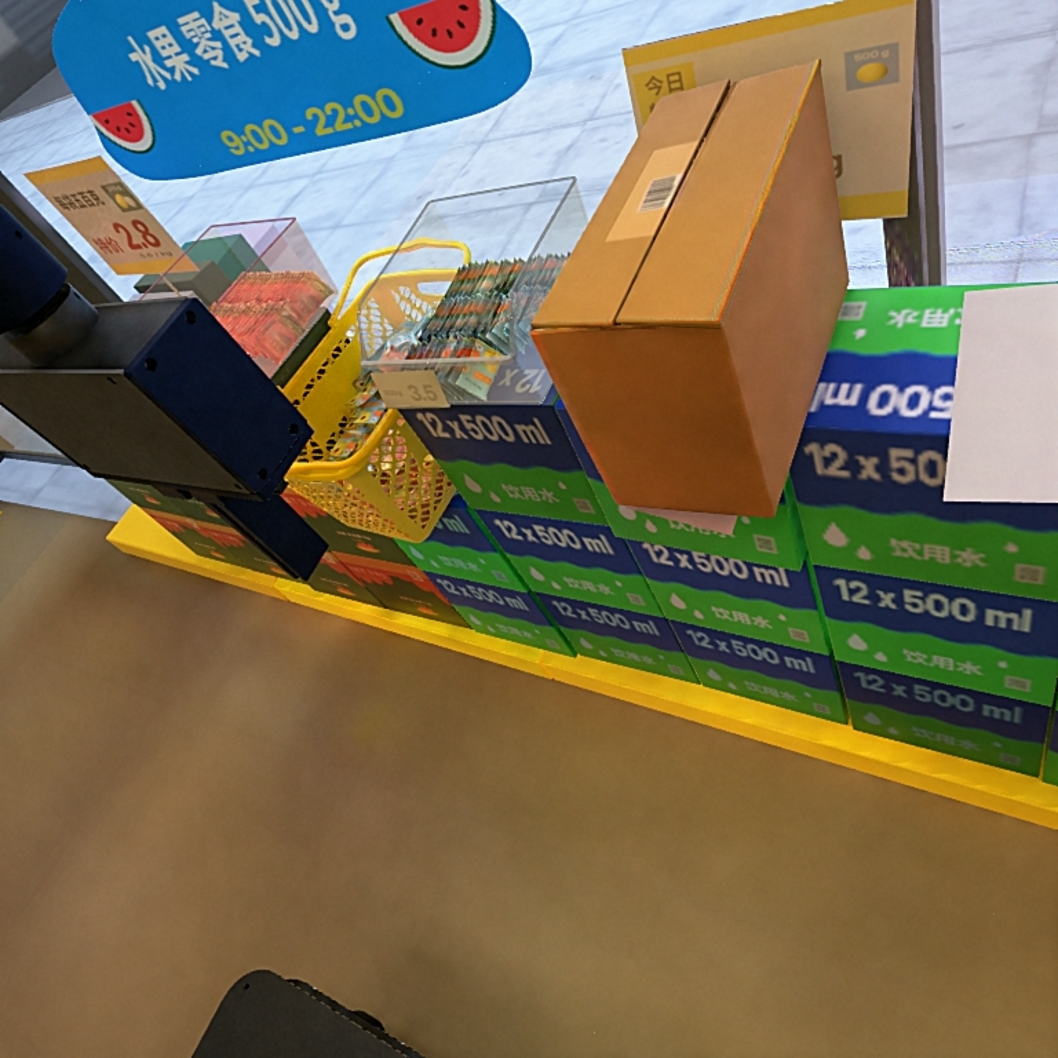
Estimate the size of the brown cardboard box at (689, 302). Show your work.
Real span ≈ 43.9 cm
Edges: (625, 505), (763, 74)
Span in the image = √((763 − 625)² + (505 − 74)²) = 453 px
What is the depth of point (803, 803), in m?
1.48
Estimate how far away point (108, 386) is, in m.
0.32
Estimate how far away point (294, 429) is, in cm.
37.1
